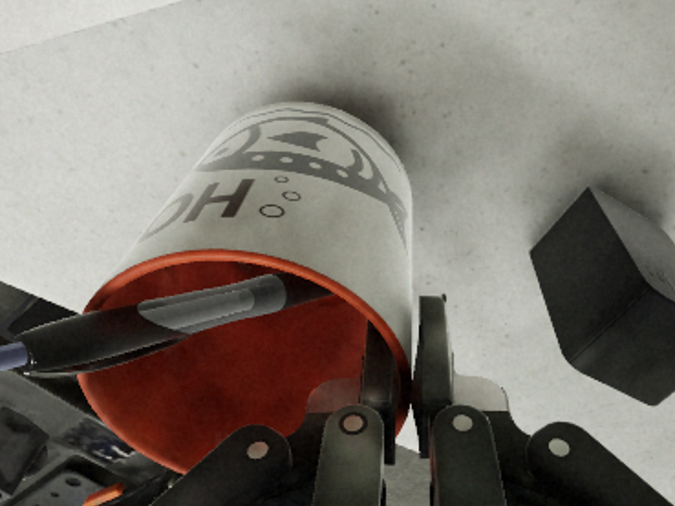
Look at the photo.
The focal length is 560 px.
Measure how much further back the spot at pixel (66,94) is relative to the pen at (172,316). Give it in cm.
Approx. 9.3 centimeters

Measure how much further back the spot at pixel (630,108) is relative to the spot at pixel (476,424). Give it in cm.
Approx. 9.7 centimeters

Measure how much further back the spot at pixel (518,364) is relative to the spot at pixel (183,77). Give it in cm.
Approx. 6.9 centimeters

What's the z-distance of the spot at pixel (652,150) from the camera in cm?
Approx. 21.6 centimeters

